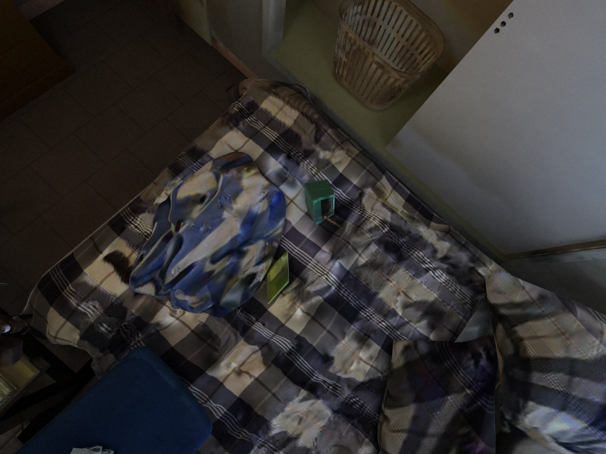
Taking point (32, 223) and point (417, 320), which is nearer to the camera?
point (417, 320)

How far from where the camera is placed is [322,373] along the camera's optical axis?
43.13 inches

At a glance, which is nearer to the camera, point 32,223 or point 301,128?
point 301,128

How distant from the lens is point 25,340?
1454 mm

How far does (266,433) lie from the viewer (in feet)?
3.334

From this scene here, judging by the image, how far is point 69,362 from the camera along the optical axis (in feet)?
5.246

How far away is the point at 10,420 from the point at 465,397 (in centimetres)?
162.7

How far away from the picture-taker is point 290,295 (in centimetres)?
108.5

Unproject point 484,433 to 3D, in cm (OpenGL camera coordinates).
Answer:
(63.8, -72.5, -102.8)

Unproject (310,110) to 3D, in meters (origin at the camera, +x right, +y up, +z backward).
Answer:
(0.031, 0.487, -1.225)

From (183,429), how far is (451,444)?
88.3 centimetres

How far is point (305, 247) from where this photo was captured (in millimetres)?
1159

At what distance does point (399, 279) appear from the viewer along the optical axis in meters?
1.203

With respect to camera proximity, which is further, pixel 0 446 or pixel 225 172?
pixel 0 446

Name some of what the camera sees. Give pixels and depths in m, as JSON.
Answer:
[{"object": "small green container", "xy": [322, 204], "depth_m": 1.134}]

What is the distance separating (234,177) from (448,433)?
119.4 centimetres

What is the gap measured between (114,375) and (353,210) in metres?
0.985

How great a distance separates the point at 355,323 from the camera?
1153 millimetres
